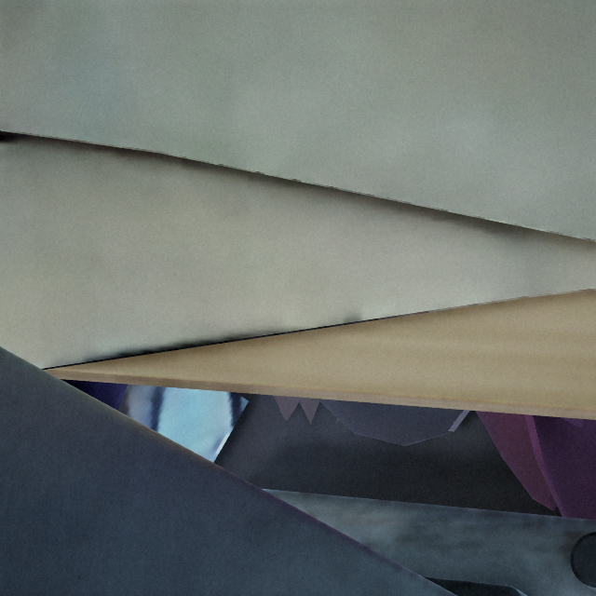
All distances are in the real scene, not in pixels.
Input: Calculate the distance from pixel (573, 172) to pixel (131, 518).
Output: ~0.285 meters
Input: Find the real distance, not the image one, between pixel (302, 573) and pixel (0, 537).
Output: The distance is about 0.331 meters.
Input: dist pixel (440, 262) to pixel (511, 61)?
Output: The distance is about 0.105 meters.
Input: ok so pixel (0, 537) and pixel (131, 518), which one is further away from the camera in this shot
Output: My answer is pixel (131, 518).
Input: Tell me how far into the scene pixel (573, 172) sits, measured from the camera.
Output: Around 0.935 meters.
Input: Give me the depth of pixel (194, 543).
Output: Roughly 0.862 meters from the viewpoint.
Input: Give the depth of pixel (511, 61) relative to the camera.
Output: Pixel (511, 61) sits about 0.962 meters away.
